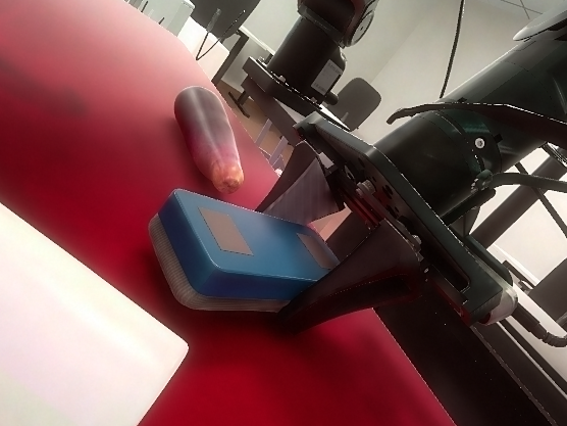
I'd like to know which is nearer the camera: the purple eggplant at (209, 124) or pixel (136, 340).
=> Pixel (136, 340)
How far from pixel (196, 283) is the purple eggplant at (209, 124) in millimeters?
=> 187 mm
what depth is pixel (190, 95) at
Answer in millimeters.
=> 355 mm
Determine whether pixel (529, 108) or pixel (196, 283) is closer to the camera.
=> Pixel (196, 283)
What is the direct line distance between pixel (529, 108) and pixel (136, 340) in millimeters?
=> 218 mm
